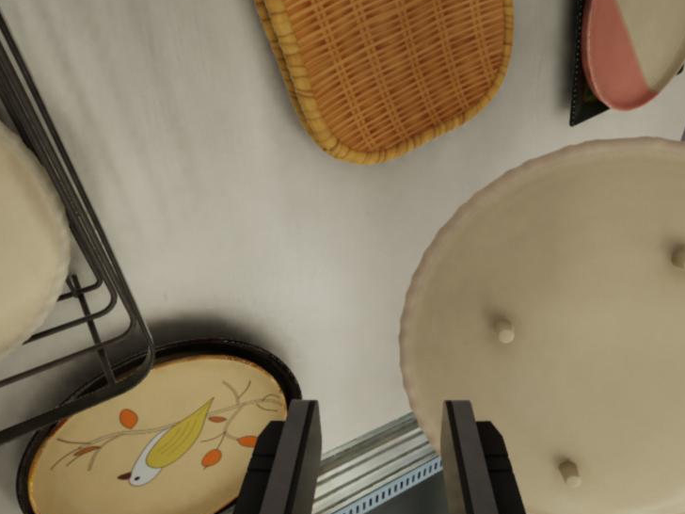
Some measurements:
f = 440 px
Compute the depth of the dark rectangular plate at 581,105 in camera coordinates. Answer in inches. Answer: about 18.5 inches
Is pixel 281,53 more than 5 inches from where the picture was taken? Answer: yep
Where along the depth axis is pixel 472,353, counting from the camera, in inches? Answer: about 7.1 inches
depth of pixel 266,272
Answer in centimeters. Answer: about 40.8 centimeters
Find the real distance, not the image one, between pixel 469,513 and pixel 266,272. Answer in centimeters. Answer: about 33.5 centimeters
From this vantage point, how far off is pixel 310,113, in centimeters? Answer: about 32.0 centimeters
